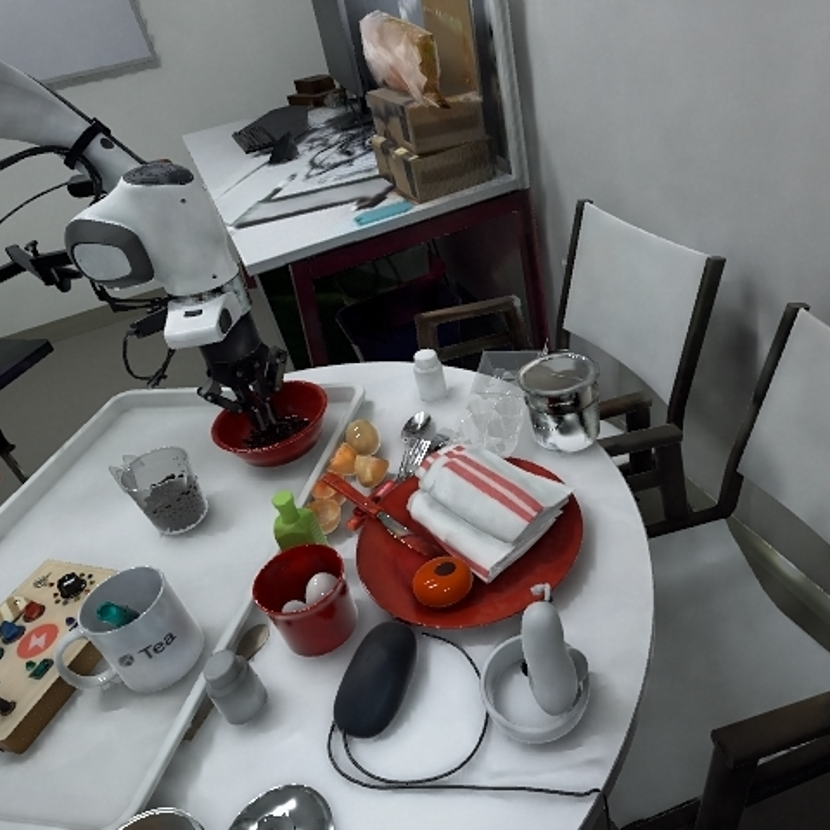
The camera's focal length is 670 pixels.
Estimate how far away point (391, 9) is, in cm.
214.5
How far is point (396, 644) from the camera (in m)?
0.635
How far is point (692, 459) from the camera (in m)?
1.677
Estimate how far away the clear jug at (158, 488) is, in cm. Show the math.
Real size ~ 11.2 cm
Endpoints: (145, 453), (177, 534)
Size in pixels = sqrt((177 - 145)**2 + (534 - 453)**2) = 87 px
Distance from the camera = focal length * real size / size in pixels = 670 * 11.2 / 87 = 86.3 cm
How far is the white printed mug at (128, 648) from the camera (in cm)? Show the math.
Real size ~ 11.6 cm
Endpoints: (90, 592), (156, 689)
Size in pixels = sqrt((156 - 90)**2 + (689 - 592)**2) = 117 px
Distance from the camera = focal length * real size / size in pixels = 670 * 11.6 / 117 = 66.4 cm
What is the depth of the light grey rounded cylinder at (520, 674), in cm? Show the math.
Real size ~ 9.2 cm
Endpoints: (480, 695), (574, 648)
Size in pixels = sqrt((574 - 480)**2 + (695 - 648)**2) = 105 px
Distance from the camera = focal length * real size / size in pixels = 670 * 9.2 / 105 = 58.7 cm
